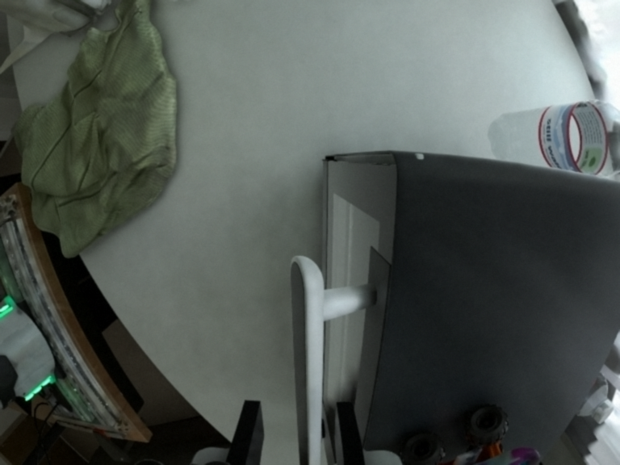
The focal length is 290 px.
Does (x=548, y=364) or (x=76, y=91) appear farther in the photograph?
(x=76, y=91)

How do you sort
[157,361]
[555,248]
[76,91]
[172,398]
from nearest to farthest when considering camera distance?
1. [555,248]
2. [76,91]
3. [157,361]
4. [172,398]

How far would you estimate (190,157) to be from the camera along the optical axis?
302 millimetres

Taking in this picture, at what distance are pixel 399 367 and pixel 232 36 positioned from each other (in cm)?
34.0

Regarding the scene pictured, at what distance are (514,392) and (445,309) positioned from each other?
0.095 metres

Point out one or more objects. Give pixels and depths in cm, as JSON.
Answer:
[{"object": "green cloth", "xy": [69, 169], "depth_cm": 27.9}]

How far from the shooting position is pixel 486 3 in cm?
23.9

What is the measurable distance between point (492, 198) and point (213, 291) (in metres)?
0.319

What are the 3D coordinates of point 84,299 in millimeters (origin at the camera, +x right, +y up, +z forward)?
(-443, -131, 445)

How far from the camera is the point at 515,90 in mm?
267

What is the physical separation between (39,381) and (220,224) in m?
0.466

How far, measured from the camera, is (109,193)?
27.7 centimetres

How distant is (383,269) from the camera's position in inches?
4.71

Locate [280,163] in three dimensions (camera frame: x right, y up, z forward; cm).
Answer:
(-3.1, 7.3, 30.2)

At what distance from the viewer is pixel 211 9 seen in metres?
0.256

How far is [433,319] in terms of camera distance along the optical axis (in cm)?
11.7

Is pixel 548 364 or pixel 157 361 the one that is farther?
pixel 157 361

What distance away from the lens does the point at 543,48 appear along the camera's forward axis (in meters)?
0.246
